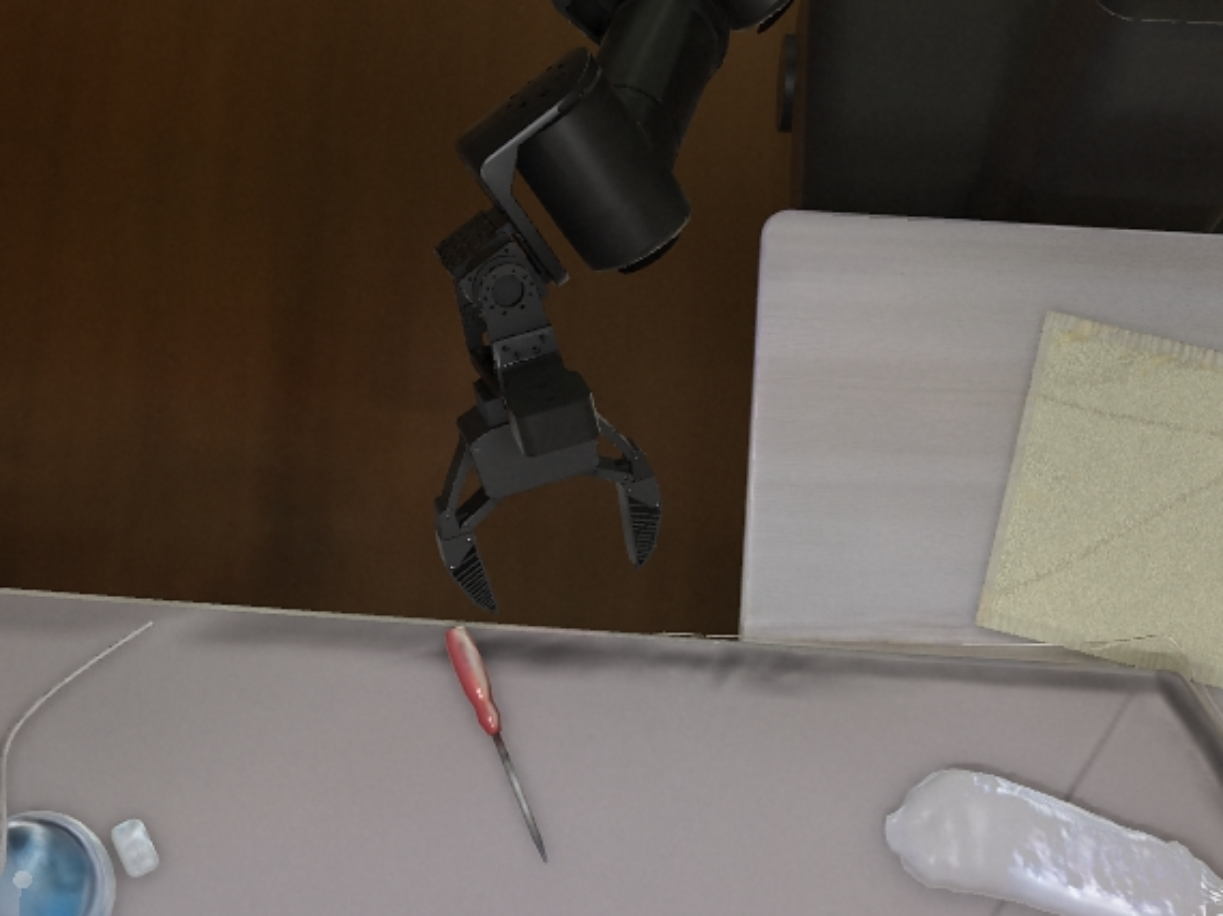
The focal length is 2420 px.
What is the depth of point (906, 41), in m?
2.294
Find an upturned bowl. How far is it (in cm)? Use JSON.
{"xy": [59, 899], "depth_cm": 162.1}
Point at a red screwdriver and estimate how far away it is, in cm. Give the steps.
Location: (468, 681)
Edges: (453, 628), (547, 862)
Span in the image = √((547 − 453)² + (862 − 628)²) = 252 px
Physical span ≈ 17.5 cm
Distance from the camera = focal length × physical span / span in the image = 2420 × 17.5 / 252 = 168.1 cm
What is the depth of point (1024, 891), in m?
1.612
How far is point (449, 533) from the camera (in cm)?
155.5
